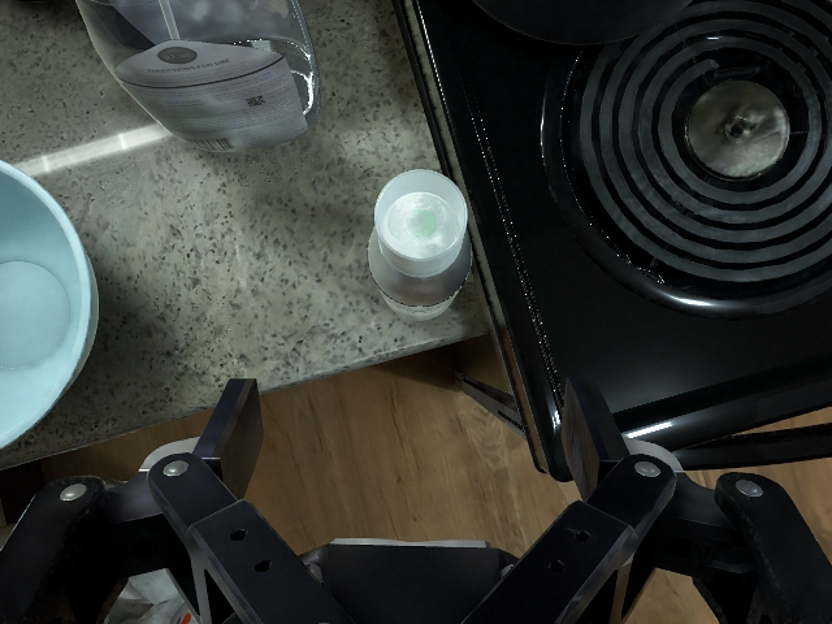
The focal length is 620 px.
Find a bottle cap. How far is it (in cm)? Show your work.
Pixel: (414, 213)
Edge pixels: (377, 231), (467, 214)
Apparent size = √((467 − 377)² + (231 − 214)²) = 92 px
Real size ≈ 3.3 cm
Distance = focal length × real size ÷ apparent size = 620 × 3.3 ÷ 92 = 22.2 cm
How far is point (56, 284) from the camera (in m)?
0.432
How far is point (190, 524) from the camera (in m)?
0.117
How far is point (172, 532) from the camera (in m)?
0.130
